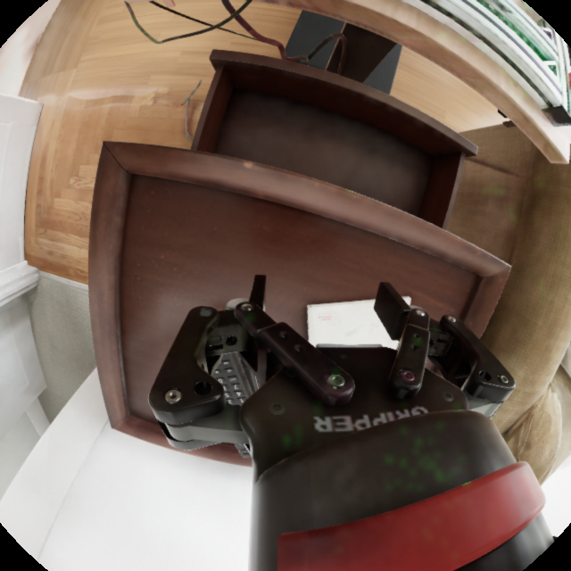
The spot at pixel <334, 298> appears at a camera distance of 11.0 in.
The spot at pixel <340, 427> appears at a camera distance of 2.5 in.
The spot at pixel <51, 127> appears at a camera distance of 26.1 in.
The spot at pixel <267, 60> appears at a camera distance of 8.4 in.
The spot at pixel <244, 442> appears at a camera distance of 2.8 in.
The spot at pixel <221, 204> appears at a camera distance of 9.4 in.
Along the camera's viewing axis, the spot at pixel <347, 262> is 10.4 in out.
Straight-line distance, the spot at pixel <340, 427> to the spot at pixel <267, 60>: 13.2 in.
